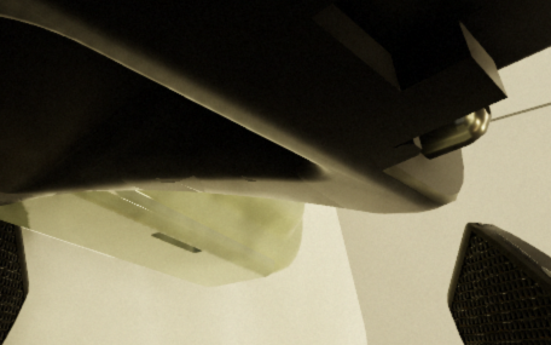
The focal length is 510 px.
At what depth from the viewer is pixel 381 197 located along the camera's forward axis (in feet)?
0.13

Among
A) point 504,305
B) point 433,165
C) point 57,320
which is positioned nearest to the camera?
point 433,165

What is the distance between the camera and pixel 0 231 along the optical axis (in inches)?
4.08

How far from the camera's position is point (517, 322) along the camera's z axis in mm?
98

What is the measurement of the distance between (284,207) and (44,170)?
0.298ft

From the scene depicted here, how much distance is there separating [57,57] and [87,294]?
0.13 meters

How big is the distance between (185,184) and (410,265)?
1.902ft

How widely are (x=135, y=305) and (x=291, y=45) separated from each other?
0.17m

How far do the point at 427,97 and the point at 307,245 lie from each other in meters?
0.33

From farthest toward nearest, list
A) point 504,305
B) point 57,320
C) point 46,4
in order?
1. point 57,320
2. point 504,305
3. point 46,4

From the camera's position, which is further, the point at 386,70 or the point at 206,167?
the point at 206,167

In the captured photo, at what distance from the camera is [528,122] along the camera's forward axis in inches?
22.36

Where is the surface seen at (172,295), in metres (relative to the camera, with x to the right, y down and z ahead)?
(-0.040, 0.047, 0.196)

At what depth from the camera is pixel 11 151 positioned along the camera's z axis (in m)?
0.06

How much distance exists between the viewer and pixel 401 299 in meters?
0.60

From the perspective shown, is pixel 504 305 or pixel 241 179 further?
pixel 504 305

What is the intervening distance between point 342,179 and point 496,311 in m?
0.08

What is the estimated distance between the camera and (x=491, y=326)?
107 millimetres

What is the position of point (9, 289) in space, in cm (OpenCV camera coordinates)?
(-5.8, 2.6, 10.9)

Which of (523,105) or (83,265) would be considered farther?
(523,105)

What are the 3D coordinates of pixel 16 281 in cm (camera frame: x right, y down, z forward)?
(-5.9, 2.5, 11.3)

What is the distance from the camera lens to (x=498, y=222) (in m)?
0.57

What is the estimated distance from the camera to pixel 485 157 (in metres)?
0.58
